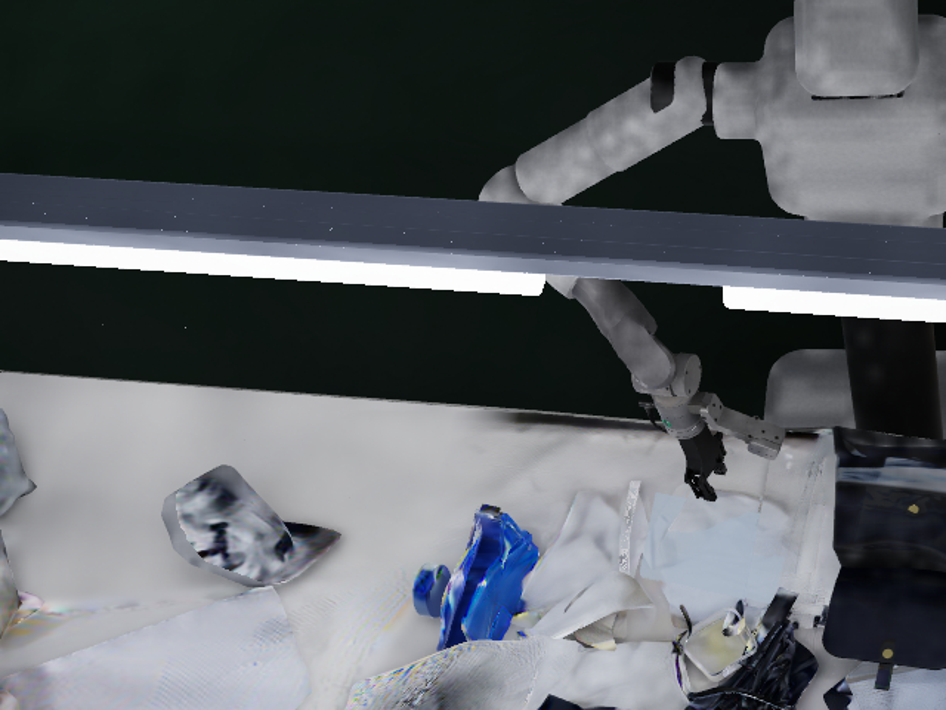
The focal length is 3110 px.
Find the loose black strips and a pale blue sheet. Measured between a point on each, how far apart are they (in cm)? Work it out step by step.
Loose black strips: pixel (788, 596), depth ~ 426.3 cm
Pale blue sheet: pixel (702, 559), depth ~ 435.3 cm
Difference in the image plane ~ 12.0 cm
Depth difference = 435.3 - 426.3 = 9.0 cm
Total distance = sqrt(difference in the image plane**2 + depth difference**2) = sqrt(12.0**2 + 9.0**2) = 15.0 cm
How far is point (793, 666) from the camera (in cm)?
422.6
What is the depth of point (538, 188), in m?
4.19
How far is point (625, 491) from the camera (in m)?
4.45
